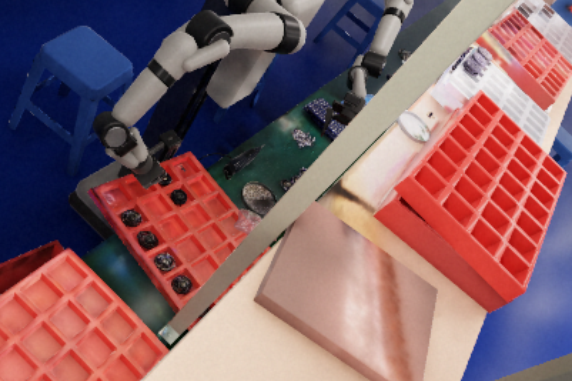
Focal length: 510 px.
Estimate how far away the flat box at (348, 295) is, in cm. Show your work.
True size ≈ 30.3 cm
Opposite edges: (278, 247), (427, 349)
Size in pixels = √((427 − 278)² + (349 − 247)²) = 181 px
Depth = focal length × true size / size in pixels = 510 × 30.3 / 181 = 85.4 cm
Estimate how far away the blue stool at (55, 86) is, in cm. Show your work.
True size ≈ 29.1 cm
Opposite edges: (30, 71), (95, 111)
Size in pixels = √((95 − 30)² + (111 − 71)²) = 76 px
Depth = focal length × true size / size in pixels = 510 × 29.1 / 76 = 195.3 cm
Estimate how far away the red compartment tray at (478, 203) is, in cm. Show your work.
True size ≈ 30.7 cm
Opposite edges: (436, 137), (542, 242)
Size in pixels = √((542 − 436)² + (242 − 137)²) = 149 px
Depth = focal length × true size / size in pixels = 510 × 30.7 / 149 = 105.1 cm
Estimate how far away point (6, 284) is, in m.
1.69
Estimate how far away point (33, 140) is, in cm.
221.6
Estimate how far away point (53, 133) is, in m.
2.28
